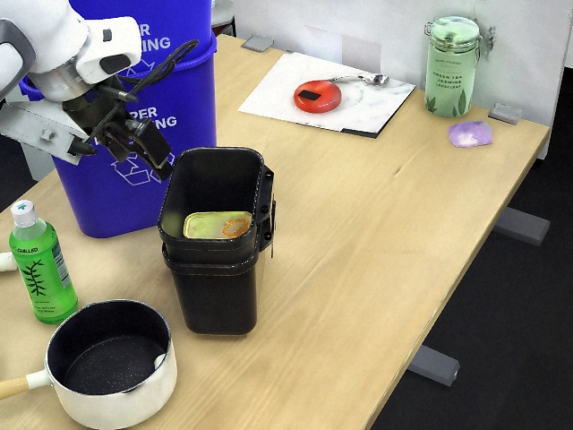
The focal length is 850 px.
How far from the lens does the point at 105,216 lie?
1.347m

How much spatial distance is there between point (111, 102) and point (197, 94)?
0.285m

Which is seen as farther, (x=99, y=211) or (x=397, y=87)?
(x=397, y=87)

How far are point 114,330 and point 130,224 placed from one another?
220mm

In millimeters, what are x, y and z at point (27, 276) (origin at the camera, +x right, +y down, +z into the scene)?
(-360, 85, 1182)

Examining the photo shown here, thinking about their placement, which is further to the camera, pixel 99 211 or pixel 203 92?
pixel 99 211

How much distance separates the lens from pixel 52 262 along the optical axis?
46.45 inches

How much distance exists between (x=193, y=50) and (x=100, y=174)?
240mm

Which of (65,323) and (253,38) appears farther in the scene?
(253,38)

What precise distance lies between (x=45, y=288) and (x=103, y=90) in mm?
373

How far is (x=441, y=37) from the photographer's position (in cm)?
147.9

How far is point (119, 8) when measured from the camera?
3.693ft

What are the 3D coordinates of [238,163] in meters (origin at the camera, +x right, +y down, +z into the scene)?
(-0.068, -0.074, 1.215)

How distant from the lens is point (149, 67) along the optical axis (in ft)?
3.936

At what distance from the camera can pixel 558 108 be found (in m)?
2.618

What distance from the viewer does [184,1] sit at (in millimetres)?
1150

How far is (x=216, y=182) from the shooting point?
1.241 meters
